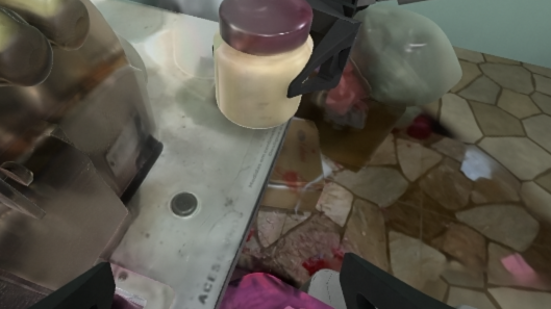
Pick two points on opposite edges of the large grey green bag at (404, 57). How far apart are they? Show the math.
Real size: about 40.5 cm
Edges: (375, 5), (430, 102)
Size in the image = sqrt((430 - 375)^2 + (102 - 5)^2) = 112 px
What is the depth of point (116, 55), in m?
0.22
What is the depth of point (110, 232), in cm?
22.1
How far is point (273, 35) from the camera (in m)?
0.22
